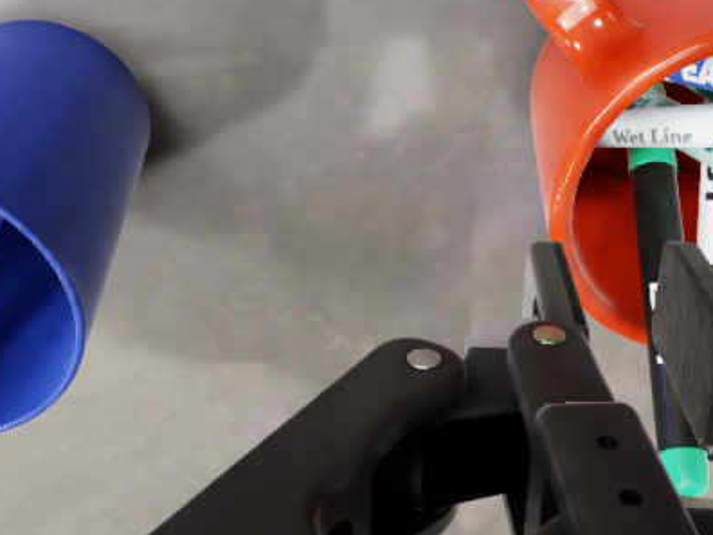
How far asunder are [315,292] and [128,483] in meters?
0.126

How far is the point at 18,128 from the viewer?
0.661 feet

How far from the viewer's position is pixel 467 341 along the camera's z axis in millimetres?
136

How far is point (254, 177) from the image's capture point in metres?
0.291

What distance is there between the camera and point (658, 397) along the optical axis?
0.208 meters

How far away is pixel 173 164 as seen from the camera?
11.35 inches

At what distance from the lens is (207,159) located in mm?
287

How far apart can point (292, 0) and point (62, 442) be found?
0.206 metres

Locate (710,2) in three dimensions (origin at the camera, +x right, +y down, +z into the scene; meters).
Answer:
(0.085, -0.064, 0.197)

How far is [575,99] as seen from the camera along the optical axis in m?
0.205

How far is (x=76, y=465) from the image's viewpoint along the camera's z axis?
14.48 inches

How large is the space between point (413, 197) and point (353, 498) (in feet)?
0.648

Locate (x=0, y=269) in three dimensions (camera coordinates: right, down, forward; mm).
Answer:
(-102, 0, 261)

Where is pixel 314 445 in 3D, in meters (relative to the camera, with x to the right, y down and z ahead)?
(-0.005, 0.021, 0.104)

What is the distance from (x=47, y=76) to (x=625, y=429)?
0.604ft

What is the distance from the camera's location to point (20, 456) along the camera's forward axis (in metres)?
0.365

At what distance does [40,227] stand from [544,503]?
4.91 inches
